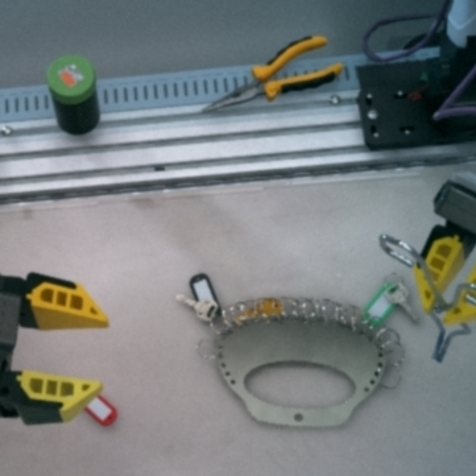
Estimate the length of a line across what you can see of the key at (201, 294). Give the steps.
True size ≈ 4.3 cm
Endpoints: (190, 285), (220, 311)
Apparent size = sqrt((220 - 190)^2 + (311 - 285)^2) = 40 px
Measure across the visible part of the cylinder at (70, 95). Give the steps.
True size ≈ 4.9 cm
Endpoints: (51, 98), (97, 92)
Apparent size = sqrt((97 - 51)^2 + (98 - 92)^2) = 46 px
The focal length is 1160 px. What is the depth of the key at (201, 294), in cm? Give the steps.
Depth = focal length * true size / apparent size = 1160 * 4.3 / 40 = 124.7 cm
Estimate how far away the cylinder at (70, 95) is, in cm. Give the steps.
Depth = focal length * true size / apparent size = 1160 * 4.9 / 46 = 123.6 cm
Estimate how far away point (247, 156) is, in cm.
126.1
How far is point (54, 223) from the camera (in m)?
1.249
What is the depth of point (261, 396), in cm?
115.8
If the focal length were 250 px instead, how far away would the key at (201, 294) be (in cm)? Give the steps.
Depth = focal length * true size / apparent size = 250 * 4.3 / 40 = 26.9 cm
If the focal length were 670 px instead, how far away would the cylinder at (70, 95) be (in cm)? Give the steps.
Depth = focal length * true size / apparent size = 670 * 4.9 / 46 = 71.4 cm
